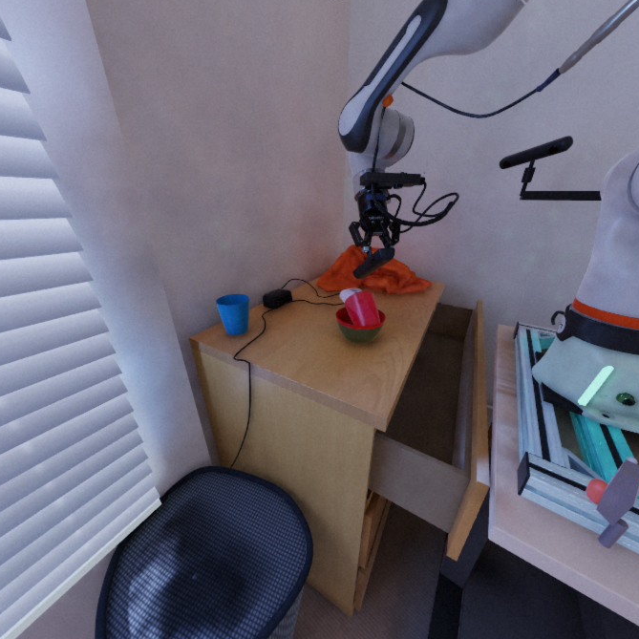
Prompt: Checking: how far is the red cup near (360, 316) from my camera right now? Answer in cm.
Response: 55.7 centimetres

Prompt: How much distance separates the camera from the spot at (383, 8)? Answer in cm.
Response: 82.3 centimetres

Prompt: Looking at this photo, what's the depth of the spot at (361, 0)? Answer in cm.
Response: 84.6 centimetres

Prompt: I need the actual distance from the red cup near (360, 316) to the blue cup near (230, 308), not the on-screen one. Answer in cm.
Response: 29.7 centimetres

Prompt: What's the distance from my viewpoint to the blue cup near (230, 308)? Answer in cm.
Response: 57.1 centimetres

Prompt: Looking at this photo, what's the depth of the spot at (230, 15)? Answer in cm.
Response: 53.9 centimetres

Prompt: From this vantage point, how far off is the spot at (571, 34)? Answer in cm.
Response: 63.7 centimetres

